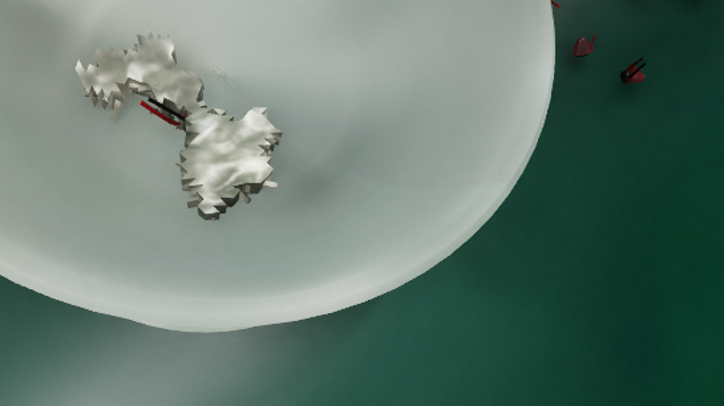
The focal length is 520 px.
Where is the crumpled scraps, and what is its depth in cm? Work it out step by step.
Location: (219, 141)
Edge pixels: (228, 115), (228, 206)
Size in pixels = 206 − 115 = 91 px
Real size ≈ 1.5 cm
Depth = focal length × real size ÷ size in pixels = 520 × 1.5 ÷ 91 = 8.6 cm
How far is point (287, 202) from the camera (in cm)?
8.4
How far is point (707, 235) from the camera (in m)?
0.146
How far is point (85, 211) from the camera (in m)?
0.071
